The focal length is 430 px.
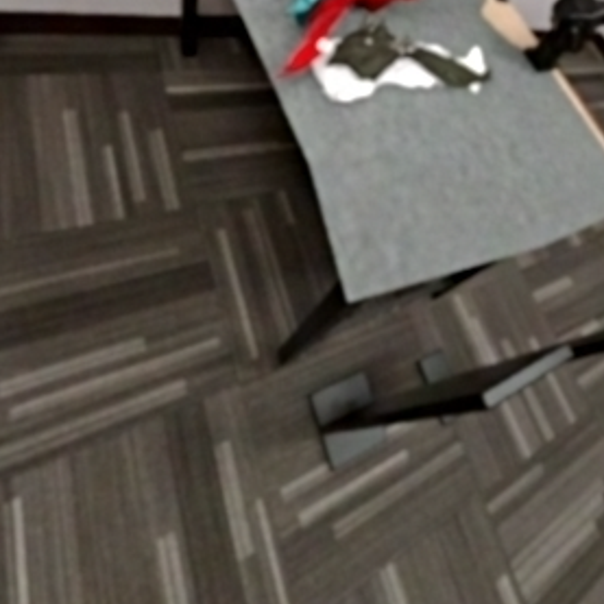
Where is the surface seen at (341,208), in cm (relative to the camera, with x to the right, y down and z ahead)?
(5.7, -12.8, 53.9)

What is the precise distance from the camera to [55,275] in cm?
123.0

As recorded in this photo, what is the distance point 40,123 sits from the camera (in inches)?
51.33

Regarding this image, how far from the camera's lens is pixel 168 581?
45.07 inches

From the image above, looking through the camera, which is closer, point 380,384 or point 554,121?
point 554,121

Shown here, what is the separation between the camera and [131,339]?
1.226m

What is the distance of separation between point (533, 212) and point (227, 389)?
866 mm

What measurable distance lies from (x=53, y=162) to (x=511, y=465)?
150.5cm

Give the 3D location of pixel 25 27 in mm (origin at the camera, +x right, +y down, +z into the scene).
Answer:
(-777, -836, 1325)

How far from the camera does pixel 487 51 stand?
0.680 metres

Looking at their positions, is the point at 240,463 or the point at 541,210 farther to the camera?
the point at 240,463

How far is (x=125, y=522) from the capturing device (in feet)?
3.786

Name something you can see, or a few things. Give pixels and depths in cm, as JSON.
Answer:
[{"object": "dark olive green shirt", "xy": [360, 51], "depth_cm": 56.4}, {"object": "black panel", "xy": [339, 426], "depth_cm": 106.0}, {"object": "white shirt", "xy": [341, 88], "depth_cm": 56.5}]

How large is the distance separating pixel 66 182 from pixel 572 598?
67.38 inches

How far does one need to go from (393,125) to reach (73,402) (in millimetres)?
931

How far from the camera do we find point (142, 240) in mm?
1279

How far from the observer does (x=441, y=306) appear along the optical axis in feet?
4.537

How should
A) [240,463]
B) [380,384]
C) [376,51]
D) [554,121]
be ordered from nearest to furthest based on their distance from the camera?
[376,51]
[554,121]
[240,463]
[380,384]
